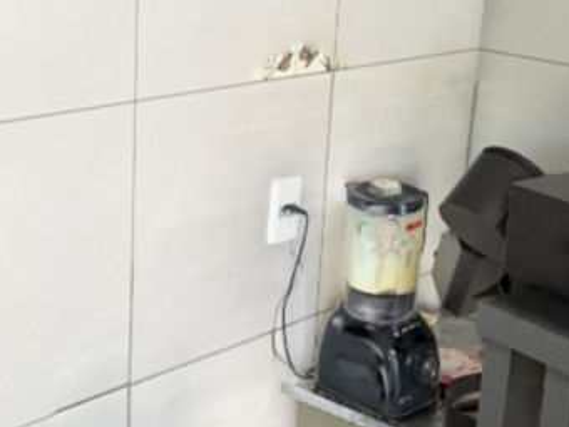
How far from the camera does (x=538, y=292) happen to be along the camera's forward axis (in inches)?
55.38

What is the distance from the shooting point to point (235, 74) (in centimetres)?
184.4

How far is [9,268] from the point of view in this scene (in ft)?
5.232

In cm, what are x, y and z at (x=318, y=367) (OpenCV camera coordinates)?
(6.2, 28.0, 209.9)

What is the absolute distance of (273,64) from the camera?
6.258ft

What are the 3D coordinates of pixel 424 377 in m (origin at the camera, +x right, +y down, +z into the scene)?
(0.243, 0.285, 2.007)

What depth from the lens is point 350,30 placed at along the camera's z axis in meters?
2.037

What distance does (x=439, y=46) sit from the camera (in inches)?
88.51

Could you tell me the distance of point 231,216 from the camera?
192.1 cm

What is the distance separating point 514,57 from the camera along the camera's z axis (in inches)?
90.74

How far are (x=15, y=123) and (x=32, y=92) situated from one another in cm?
4.6
